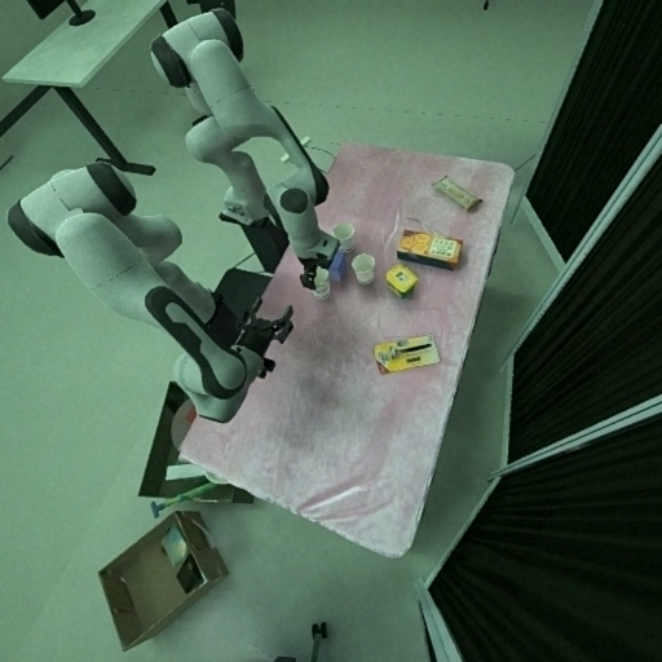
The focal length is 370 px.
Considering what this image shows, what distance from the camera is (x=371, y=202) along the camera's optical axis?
142.6 cm

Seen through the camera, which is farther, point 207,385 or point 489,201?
point 489,201

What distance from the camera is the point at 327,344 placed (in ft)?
3.885

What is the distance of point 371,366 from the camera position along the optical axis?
1.126 meters

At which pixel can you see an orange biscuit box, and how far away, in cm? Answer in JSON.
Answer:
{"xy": [431, 255], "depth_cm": 120.8}

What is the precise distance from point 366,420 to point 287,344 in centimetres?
36.0

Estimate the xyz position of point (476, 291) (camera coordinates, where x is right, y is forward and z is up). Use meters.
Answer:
(0.469, 1.181, 0.127)

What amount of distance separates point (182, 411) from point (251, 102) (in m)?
1.328

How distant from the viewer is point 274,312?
1.273 meters

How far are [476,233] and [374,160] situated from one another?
55.0 cm

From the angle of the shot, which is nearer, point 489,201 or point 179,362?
point 179,362

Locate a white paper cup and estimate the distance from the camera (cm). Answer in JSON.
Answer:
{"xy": [361, 261], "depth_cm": 124.1}

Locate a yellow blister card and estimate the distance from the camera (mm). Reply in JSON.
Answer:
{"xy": [388, 362], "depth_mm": 1119}

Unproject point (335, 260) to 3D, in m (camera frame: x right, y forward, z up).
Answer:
(0.015, 1.233, 0.237)

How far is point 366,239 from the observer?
1.348 metres

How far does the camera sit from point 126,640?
4.443ft

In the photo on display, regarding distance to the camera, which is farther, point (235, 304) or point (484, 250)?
point (235, 304)

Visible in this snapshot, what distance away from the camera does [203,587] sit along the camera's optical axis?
55.66 inches

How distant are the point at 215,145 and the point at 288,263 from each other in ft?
1.455

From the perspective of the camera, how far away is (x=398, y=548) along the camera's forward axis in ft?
2.966
